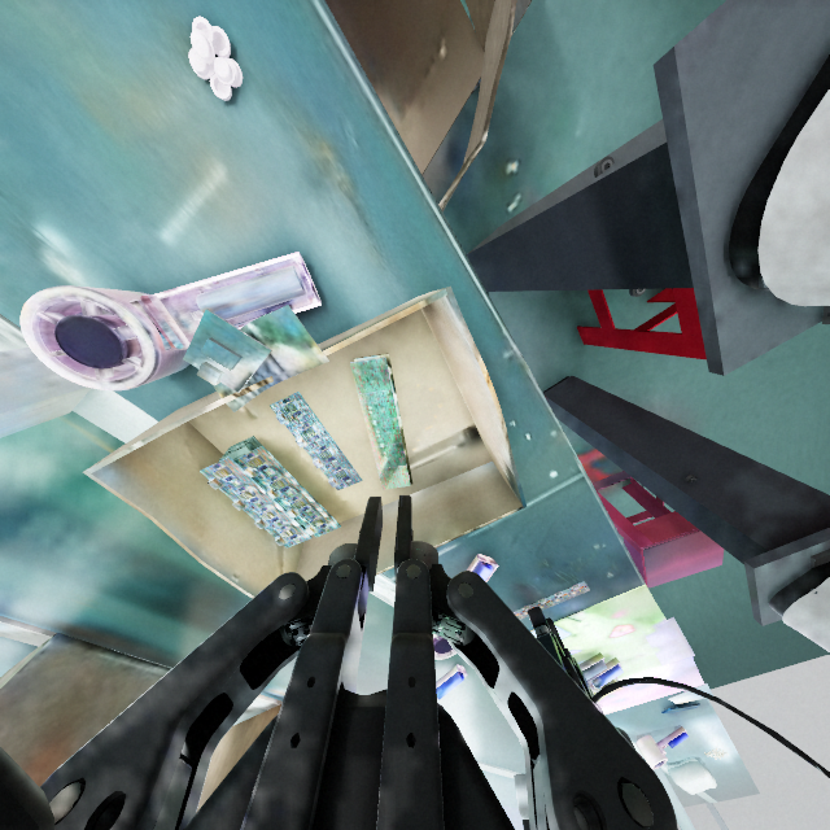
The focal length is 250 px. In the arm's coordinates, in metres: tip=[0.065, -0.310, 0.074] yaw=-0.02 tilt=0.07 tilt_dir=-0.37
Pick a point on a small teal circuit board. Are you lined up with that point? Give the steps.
Small teal circuit board: pixel (244, 359)
Spot straight below the gripper: (393, 419)
Error right in the picture ≈ -0.067 m
Error up in the picture ≈ 0.079 m
Picture right, in the arm's axes = (cos(yaw), sin(yaw)) = (cos(-0.02), sin(-0.02)) = (1.000, -0.020)
Picture up, in the arm's axes = (-sin(yaw), cos(yaw)) = (0.020, 1.000)
Move = error right · picture right + error up · picture up = -0.067 · (1.000, -0.020) + 0.079 · (0.020, 1.000) = (-0.065, 0.080) m
Target = tip + move = (0.065, -0.310) + (-0.065, 0.080) = (0.000, -0.230) m
Length of the move = √((-0.065)² + 0.080²) = 0.103 m
Lined up (within 0.02 m)? 0.103 ≥ 0.02, so no
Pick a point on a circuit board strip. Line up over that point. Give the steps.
Circuit board strip: pixel (392, 463)
Spot straight below the gripper: (393, 419)
Error right in the picture ≈ -0.003 m
Error up in the picture ≈ -0.051 m
Picture right, in the arm's axes = (cos(yaw), sin(yaw)) = (cos(-0.02), sin(-0.02)) = (1.000, -0.020)
Picture up, in the arm's axes = (-sin(yaw), cos(yaw)) = (0.020, 1.000)
Move = error right · picture right + error up · picture up = -0.003 · (1.000, -0.020) + (-0.051) · (0.020, 1.000) = (-0.004, -0.051) m
Target = tip + move = (0.065, -0.310) + (-0.004, -0.051) = (0.061, -0.361) m
Length of the move = √((-0.004)² + (-0.051)²) = 0.051 m
Lined up before moving (within 0.02 m)? 0.051 ≥ 0.02, so no
